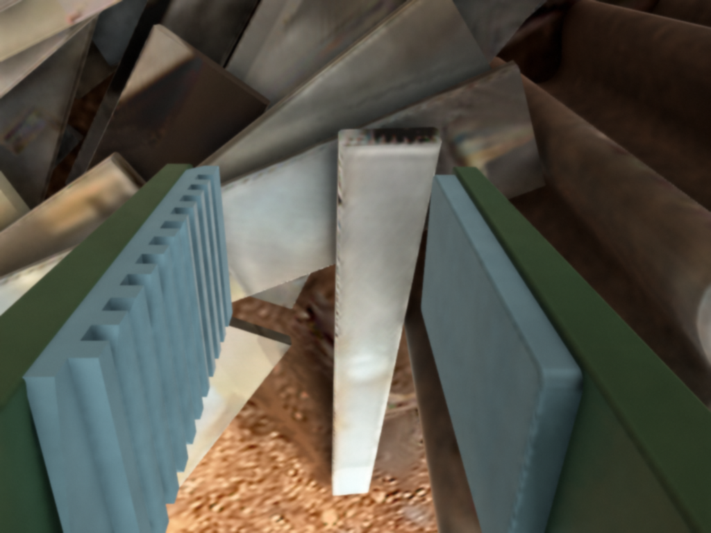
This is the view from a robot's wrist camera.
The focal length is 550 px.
Question: hand lined up w/ the point at column 273, row 261 to within 0.02 meters?
a: Yes b: No
Answer: b: No

Question: how far forward along the approach axis is the grey metal bar located at column 367, row 185 relative to the finger tips
a: 0.05 meters b: 0.03 meters c: 0.02 meters d: 0.08 meters
Answer: b: 0.03 meters

Question: Does the ray from the fingers go within 0.02 meters of the grey metal bar located at column 367, row 185?
a: Yes b: No
Answer: a: Yes

